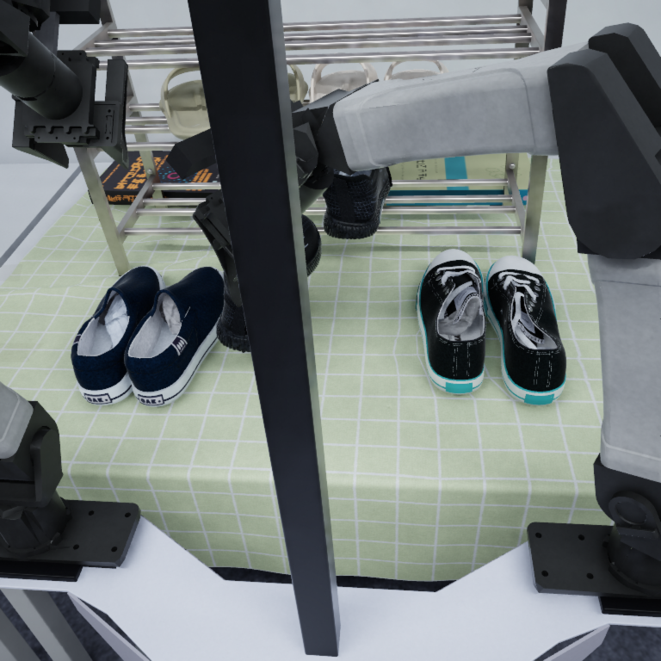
How far from the camera would you say the metal shoe rack at column 105, row 46 is (cm)? A rough figure will do. Digits only.
Answer:
95
How distant is the dark blue slip-on shoe at column 185, row 331 from the metal shoe rack at column 105, row 46 (cm)? A rough figure will do. Digits only.
Answer:
45
The dark blue slip-on shoe at column 185, row 331: less than 100 cm from camera? (Y/N)
Answer:
Y.
Looking at this photo, what's the depth of the black canvas shoe at column 517, row 323 (cm)? A rough figure will do. Digits only.
Answer:
82
Estimate the distance from the camera to pixel column 103, row 509. Report lengths in cm. A rough figure will do. Digits only.
Answer:
69
Could you work out the distance between pixel column 213, row 261 and pixel column 325, row 410 (cm)? A rough figure will do. Digits only.
Answer:
39
depth of pixel column 213, row 261
Report lengths in cm. A rough figure will do. Digits only.
Answer:
107
Pick the nearer of pixel column 299, row 323 and pixel column 246, row 114.
Answer:
pixel column 246, row 114
